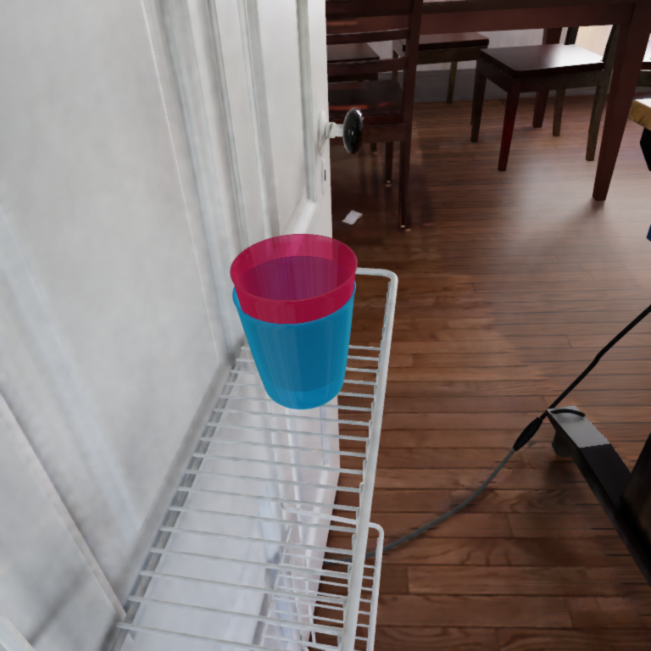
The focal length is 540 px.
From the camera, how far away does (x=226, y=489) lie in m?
0.43

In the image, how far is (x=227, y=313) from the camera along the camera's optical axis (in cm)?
41.8

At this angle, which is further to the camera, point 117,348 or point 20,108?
point 117,348

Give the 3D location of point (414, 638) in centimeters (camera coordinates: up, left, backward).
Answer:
(-56.0, -16.0, -96.9)

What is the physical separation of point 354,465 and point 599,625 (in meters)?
0.56

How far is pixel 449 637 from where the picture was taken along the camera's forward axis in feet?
3.17

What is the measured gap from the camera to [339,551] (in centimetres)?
28.8

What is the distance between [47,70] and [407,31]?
181.0 cm

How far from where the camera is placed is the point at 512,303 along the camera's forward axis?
1.74 meters

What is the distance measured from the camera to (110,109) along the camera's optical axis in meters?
0.24

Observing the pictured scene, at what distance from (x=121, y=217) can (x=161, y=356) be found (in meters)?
0.09

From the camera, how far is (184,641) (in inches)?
14.44

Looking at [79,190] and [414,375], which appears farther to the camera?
[414,375]

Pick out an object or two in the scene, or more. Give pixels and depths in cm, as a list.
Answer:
- pink cup [314, 269]: 36.9 cm
- blue cup [308, 363]: 33.1 cm
- chair [384, 113]: 192.8 cm

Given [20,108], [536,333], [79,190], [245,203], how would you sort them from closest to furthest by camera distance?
[20,108], [79,190], [245,203], [536,333]

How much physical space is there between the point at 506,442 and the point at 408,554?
1.265 ft

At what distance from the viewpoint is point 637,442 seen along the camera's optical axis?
1.28m

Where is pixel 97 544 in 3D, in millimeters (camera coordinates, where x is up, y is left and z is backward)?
(-108, 112, -267)
